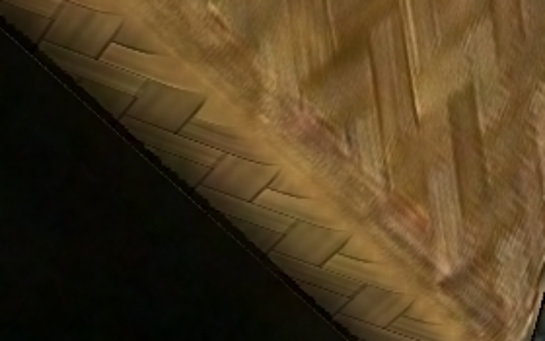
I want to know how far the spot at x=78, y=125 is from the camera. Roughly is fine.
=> Approximately 39 inches
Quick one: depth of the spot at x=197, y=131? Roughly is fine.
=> Approximately 41 inches
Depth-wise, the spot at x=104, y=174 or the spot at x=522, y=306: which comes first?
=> The spot at x=104, y=174
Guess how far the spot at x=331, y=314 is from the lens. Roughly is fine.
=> Approximately 45 inches
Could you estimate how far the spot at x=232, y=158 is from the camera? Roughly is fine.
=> Approximately 41 inches
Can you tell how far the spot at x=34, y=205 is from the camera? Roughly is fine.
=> Approximately 41 inches
